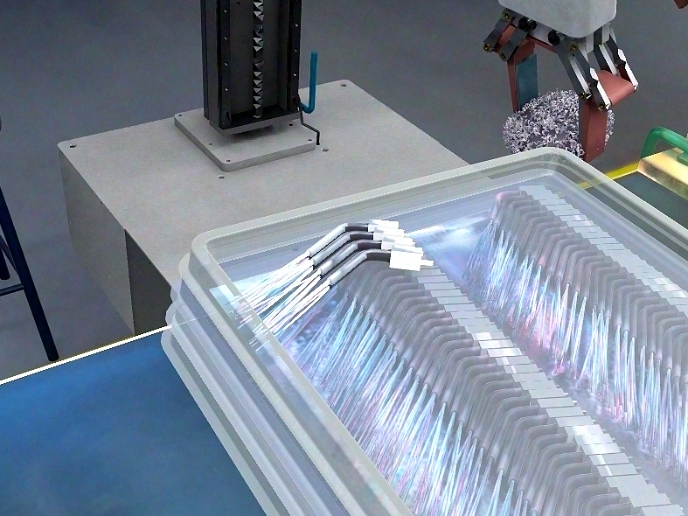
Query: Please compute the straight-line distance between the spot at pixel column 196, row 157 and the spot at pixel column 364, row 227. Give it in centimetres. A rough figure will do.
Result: 93 centimeters.
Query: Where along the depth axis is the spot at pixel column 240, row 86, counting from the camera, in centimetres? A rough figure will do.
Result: 144 centimeters.
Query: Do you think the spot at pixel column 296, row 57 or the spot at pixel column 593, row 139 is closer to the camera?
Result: The spot at pixel column 593, row 139.
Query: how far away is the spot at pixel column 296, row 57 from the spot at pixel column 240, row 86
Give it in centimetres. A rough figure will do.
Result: 10 centimeters.
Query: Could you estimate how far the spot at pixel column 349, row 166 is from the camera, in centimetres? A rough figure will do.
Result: 145 centimeters.
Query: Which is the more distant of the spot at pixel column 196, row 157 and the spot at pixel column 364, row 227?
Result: The spot at pixel column 196, row 157.
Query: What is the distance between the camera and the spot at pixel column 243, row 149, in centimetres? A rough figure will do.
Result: 145 centimeters.
